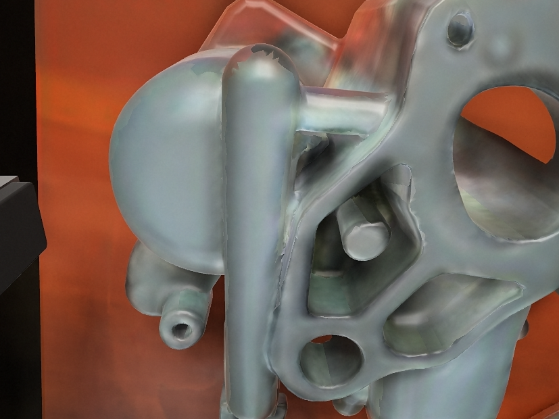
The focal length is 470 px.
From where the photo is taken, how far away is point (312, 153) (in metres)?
0.067

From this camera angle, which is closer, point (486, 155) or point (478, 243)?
point (478, 243)

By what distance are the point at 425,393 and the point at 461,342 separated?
0.015 metres

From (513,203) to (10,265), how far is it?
0.244 ft

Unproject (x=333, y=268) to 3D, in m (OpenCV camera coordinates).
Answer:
(0.008, 0.009, 0.073)

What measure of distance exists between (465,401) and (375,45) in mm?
56

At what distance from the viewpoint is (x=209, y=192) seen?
0.062 m

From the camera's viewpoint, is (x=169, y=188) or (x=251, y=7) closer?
(x=169, y=188)

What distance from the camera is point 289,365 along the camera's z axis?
0.217ft

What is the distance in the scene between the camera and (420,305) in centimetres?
7.0

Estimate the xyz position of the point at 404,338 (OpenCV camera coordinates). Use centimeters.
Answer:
(1.8, 1.9, 6.8)

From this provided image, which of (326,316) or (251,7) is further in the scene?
(251,7)

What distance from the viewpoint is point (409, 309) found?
71 mm

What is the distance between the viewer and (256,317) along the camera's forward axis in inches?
2.49

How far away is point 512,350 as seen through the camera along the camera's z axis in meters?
0.072

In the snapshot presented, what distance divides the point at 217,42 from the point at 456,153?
4.8cm

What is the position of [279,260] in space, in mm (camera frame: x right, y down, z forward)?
(0, 7, 63)

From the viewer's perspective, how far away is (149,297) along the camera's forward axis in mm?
85

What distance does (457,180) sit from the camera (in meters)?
0.078

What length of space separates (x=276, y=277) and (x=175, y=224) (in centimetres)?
1.5
